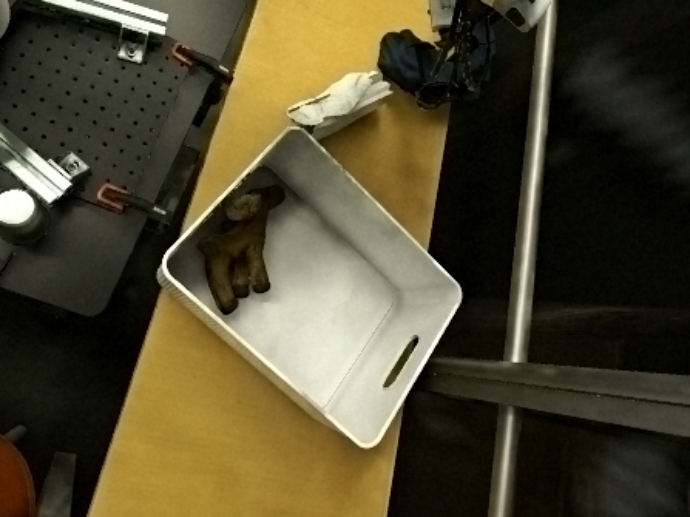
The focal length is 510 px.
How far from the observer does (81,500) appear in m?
1.341

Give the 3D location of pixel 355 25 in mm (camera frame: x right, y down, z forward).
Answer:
(21, -480, 996)

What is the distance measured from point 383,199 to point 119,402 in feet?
3.123

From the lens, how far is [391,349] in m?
0.866

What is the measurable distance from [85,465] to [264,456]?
80.0cm

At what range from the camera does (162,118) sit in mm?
771

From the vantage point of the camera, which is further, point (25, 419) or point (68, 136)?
point (25, 419)

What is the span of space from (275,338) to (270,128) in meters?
0.364

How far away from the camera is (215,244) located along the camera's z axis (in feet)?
2.494

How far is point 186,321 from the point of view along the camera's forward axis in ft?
2.566

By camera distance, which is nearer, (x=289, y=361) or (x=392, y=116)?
(x=289, y=361)

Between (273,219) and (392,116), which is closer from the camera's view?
(273,219)

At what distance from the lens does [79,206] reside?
716 millimetres

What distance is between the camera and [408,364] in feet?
2.619

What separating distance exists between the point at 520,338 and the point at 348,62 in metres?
0.602

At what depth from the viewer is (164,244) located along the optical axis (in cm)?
149.7

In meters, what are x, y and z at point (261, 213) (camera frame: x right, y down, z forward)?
(-0.134, -0.073, 0.801)

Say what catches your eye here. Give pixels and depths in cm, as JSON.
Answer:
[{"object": "brown plush animal", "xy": [255, 209], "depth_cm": 79.0}, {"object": "white container", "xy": [329, 368], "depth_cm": 87.6}, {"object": "crumpled cloth", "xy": [328, 114], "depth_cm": 86.6}, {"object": "cup", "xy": [28, 219], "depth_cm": 60.6}]
